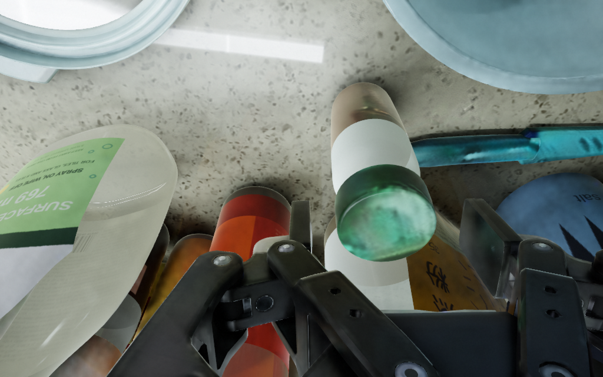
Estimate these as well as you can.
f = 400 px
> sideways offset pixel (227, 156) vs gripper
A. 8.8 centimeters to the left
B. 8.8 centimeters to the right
A
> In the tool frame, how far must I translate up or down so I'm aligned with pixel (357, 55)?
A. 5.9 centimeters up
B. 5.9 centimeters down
A
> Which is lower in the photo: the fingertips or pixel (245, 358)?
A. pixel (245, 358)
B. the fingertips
A
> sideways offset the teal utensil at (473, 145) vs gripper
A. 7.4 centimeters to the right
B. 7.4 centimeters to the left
A
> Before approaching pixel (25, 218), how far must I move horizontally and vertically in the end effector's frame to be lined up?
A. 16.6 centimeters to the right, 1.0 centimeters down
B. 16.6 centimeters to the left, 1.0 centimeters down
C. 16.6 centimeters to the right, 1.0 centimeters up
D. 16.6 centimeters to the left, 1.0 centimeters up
B
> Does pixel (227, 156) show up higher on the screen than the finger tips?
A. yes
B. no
A
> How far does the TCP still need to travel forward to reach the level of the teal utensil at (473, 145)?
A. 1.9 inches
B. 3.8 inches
B
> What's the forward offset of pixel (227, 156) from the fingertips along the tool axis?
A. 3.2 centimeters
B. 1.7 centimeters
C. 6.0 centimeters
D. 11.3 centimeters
D
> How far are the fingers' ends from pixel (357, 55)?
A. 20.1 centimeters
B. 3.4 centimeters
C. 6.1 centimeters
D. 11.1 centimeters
D
